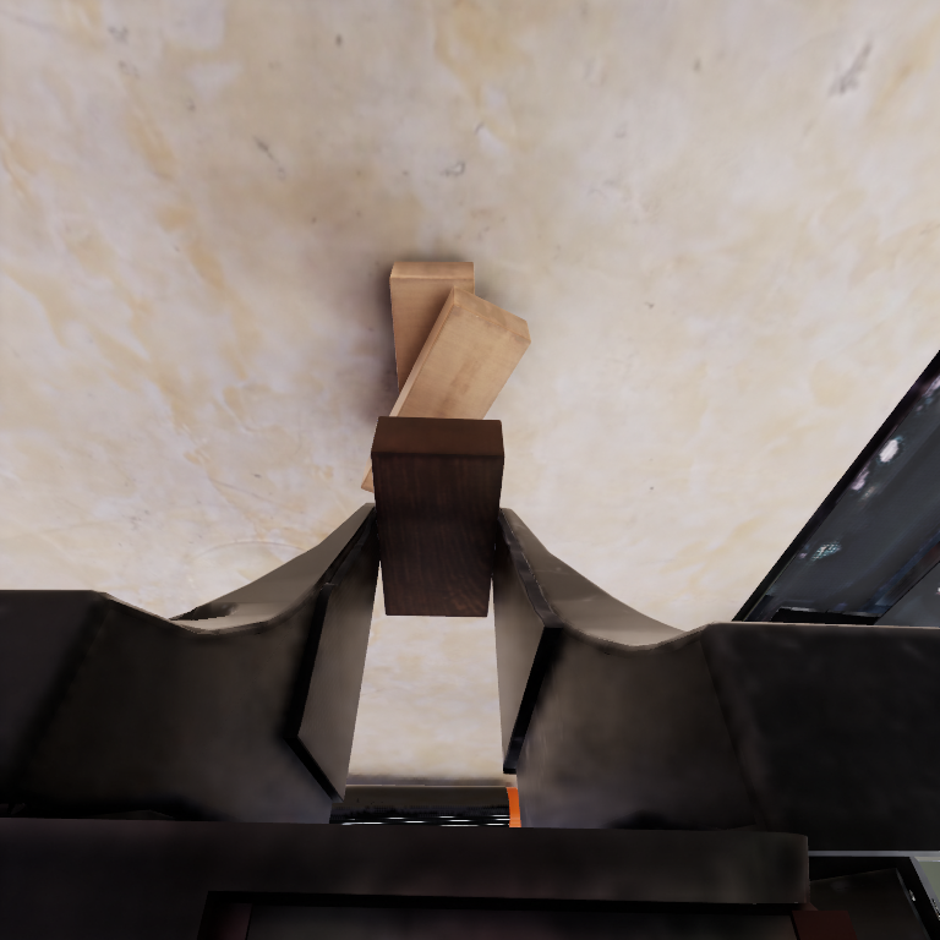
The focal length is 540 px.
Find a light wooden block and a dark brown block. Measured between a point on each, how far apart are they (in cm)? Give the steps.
Light wooden block: pixel (475, 376), depth ≈ 16.2 cm
Dark brown block: pixel (442, 493), depth ≈ 12.6 cm
Gap in the image plane ≈ 3.5 cm
Depth gap = 16.2 − 12.6 = 3.6 cm
Straight-line distance = √(gap in the image plane² + depth gap²) = √(3.5² + 3.6²) = 5.0 cm
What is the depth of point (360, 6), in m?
0.132
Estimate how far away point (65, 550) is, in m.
0.253
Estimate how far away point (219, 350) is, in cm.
18.9
